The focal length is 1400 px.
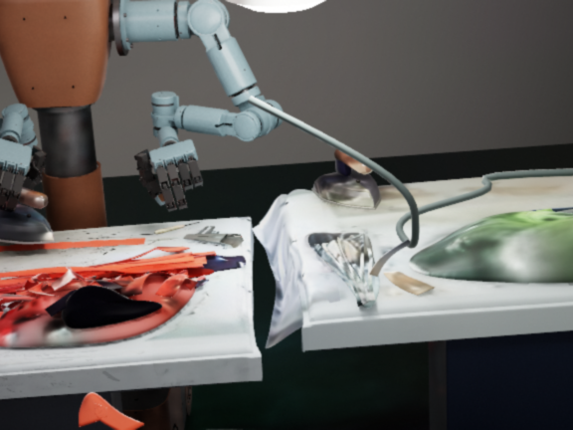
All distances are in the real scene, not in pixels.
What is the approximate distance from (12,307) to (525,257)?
1.09m

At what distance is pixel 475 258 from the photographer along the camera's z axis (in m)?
2.94

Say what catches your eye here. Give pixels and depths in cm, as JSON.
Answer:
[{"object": "dark scraps", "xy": [221, 261], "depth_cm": 317.9}, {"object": "white cloth", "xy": [274, 225], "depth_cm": 340.1}]

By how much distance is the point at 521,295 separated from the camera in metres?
2.86

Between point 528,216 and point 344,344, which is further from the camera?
point 528,216

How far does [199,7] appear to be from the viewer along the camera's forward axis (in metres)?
3.44

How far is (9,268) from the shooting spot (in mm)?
3223

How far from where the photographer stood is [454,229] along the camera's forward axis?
3.18 meters

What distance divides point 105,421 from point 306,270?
2.142 feet

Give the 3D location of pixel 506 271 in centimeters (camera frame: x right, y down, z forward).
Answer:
(45.6, 11.6, 290.1)

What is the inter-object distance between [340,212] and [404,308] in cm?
52.4

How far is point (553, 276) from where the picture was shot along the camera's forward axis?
9.467 ft

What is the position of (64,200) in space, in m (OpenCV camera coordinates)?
(-0.574, -0.037, 3.633)

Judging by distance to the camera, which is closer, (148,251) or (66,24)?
(148,251)

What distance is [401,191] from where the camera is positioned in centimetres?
282.4

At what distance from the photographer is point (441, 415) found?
119.12 inches

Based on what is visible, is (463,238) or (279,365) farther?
(279,365)

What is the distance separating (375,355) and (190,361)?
67.98 inches
